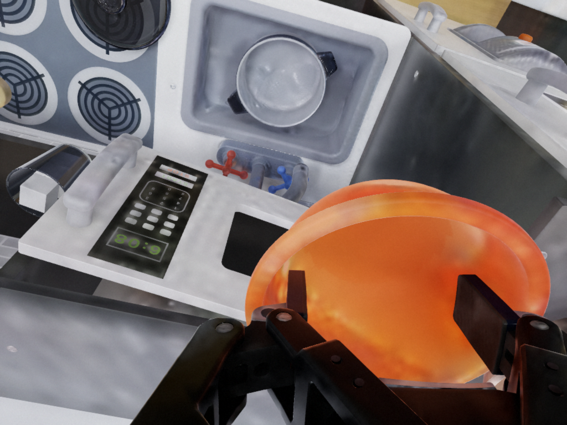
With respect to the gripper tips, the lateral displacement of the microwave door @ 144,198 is 15.3cm left.
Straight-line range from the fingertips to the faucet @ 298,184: 27.3cm.
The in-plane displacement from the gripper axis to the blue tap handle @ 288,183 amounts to 4.6cm left and 2.1cm down.
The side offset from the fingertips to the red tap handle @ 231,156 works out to 12.3cm left.
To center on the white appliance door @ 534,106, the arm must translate right.
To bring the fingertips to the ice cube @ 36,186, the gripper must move 24.3cm left, 1.8cm up and 13.6cm forward.
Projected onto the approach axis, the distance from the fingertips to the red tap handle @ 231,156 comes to 35.5cm.
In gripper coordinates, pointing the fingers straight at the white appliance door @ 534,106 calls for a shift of 14.7cm right and 8.0cm up.
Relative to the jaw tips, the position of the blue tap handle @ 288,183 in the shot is higher.
